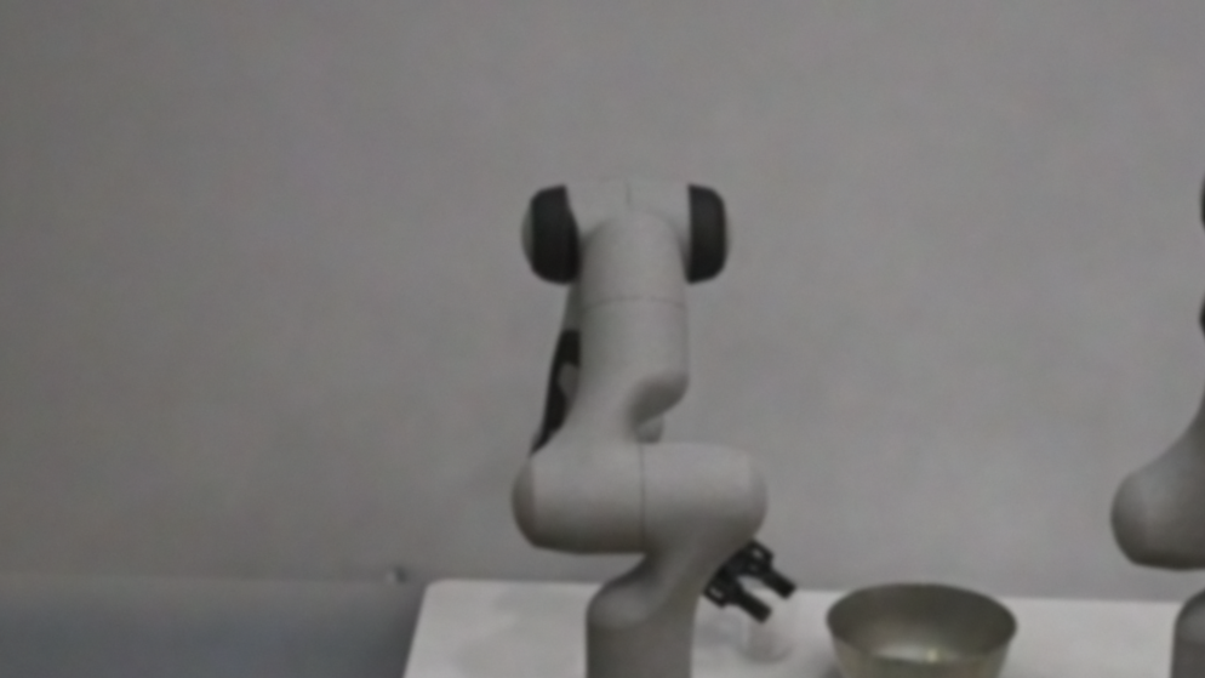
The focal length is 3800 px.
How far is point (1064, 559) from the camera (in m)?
4.574
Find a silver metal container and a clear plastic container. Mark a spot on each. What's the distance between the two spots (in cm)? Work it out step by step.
Silver metal container: pixel (901, 614), depth ≈ 439.3 cm
Clear plastic container: pixel (786, 614), depth ≈ 437.5 cm
Difference across the image ≈ 13.3 cm
Depth difference = 439.3 - 437.5 = 1.8 cm
Total distance = sqrt(difference across the image^2 + depth difference^2) = sqrt(13.3^2 + 1.8^2) = 13.4 cm
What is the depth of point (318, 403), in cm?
449.1
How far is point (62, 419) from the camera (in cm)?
450.1
